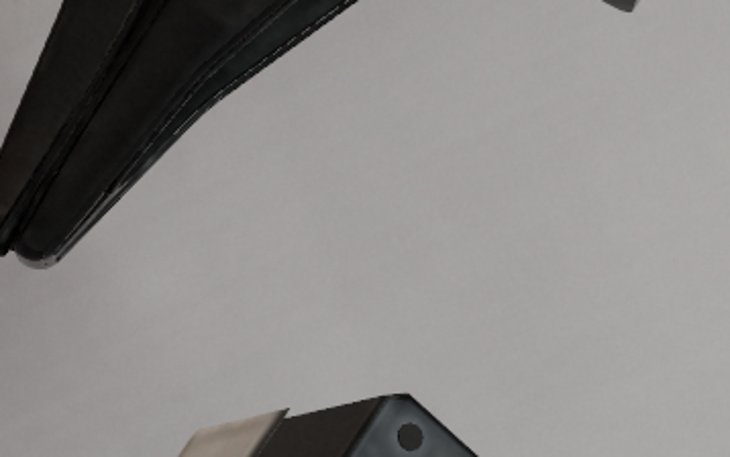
Prompt: Estimate depth: pixel x=571, y=184. [centimetres]
Response: 90.3 cm

Prompt: Who's closer to the camera, pixel x=113, y=194 or pixel x=100, y=455?
Response: pixel x=113, y=194

Prompt: Less than 40 cm between the lens and pixel x=398, y=47?
Response: nope

Prompt: How far away does pixel x=149, y=413 sit from the point where this was shot in centimetres?
Response: 89.0 cm

Prompt: Estimate the camera's range to pixel x=235, y=113. [centimetres]
Response: 90.2 cm

